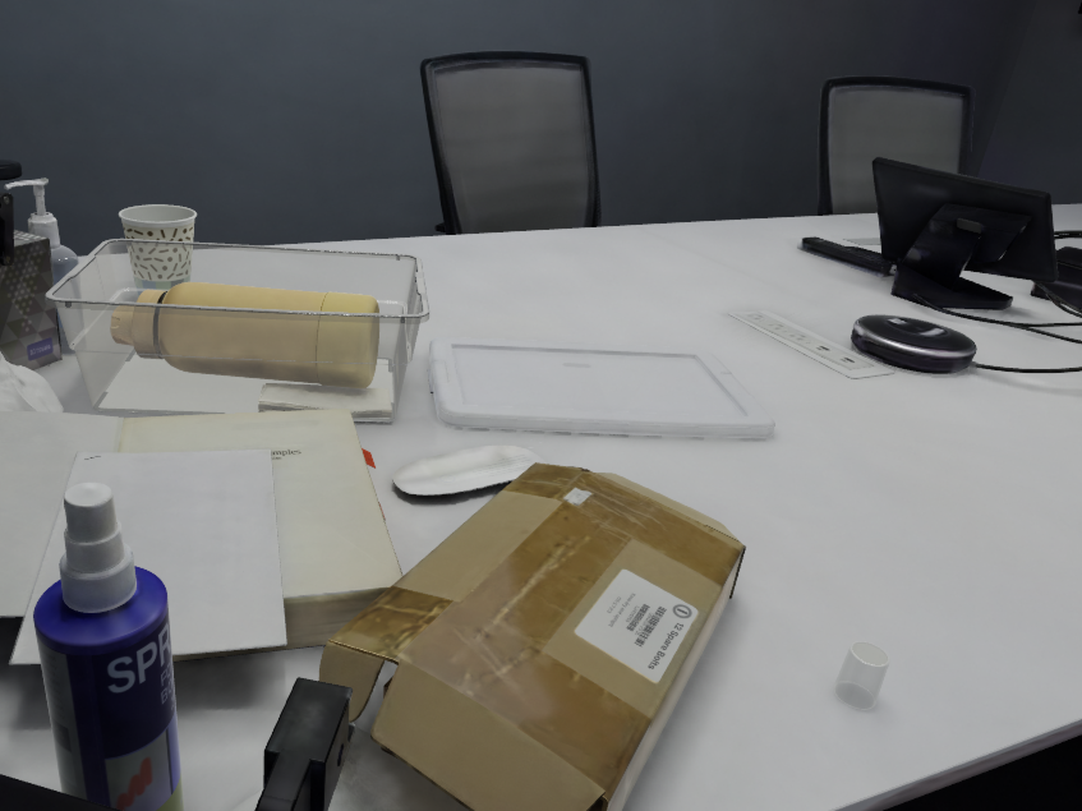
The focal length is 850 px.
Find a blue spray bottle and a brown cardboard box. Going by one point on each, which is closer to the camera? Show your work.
Blue spray bottle: pixel (119, 715), depth ~ 34.0 cm
Brown cardboard box: pixel (523, 717), depth ~ 40.6 cm
Depths: 34.0 < 40.6
Answer: blue spray bottle
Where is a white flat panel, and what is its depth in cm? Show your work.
Location: (668, 402)
Opposite edges: (429, 380), (752, 395)
Apparent span = sqrt((752 - 429)**2 + (395 - 380)**2) = 323 px
True span ~ 34.0 cm
Distance = focal length * true span / apparent span = 850 * 34.0 / 323 = 89.5 cm
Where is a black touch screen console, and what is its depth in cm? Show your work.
Location: (937, 207)
Opposite edges: (879, 226), (1057, 264)
Apparent span = sqrt((1057 - 879)**2 + (264 - 226)**2) = 182 px
True span ~ 26.5 cm
Distance = focal length * true span / apparent span = 850 * 26.5 / 182 = 123.8 cm
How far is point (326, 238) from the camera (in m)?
2.416
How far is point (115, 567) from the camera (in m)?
0.329
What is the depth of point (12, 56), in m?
1.928
